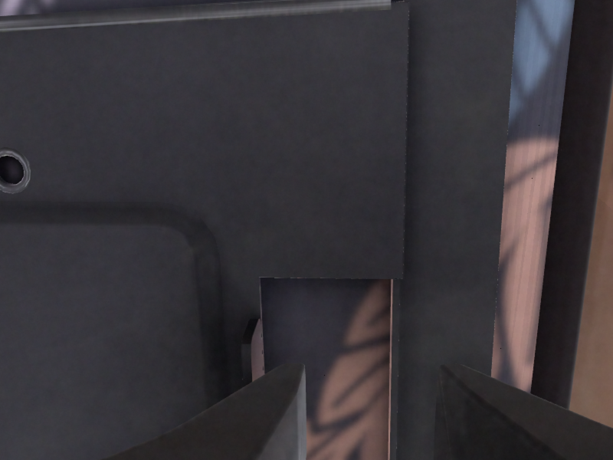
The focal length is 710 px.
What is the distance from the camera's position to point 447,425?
7.4cm

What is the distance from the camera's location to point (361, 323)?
10.9 centimetres

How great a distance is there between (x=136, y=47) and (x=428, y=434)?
7.2cm

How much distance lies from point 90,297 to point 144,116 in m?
0.02

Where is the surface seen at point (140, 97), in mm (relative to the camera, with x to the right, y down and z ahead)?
(-19, -15, 84)

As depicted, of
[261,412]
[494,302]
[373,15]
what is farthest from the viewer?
[494,302]

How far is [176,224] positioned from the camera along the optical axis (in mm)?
87

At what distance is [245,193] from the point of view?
0.09 metres

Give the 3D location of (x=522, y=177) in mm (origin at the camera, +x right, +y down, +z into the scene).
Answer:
(31, -8, 102)

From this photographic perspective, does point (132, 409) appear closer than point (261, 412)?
No

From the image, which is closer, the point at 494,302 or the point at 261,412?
the point at 261,412

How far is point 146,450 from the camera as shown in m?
0.04

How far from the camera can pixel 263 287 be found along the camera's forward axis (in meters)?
0.11

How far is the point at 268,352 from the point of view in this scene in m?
0.11

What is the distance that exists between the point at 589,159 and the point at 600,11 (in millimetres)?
20

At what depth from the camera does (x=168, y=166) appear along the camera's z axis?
0.284ft

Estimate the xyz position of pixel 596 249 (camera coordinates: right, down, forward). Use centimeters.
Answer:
(4.5, 0.3, 10.8)

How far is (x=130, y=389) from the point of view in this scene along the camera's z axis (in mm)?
94

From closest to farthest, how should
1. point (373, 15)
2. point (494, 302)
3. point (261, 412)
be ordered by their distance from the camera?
point (261, 412), point (373, 15), point (494, 302)

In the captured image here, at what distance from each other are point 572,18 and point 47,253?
0.246 feet

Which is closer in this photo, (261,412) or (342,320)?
(261,412)
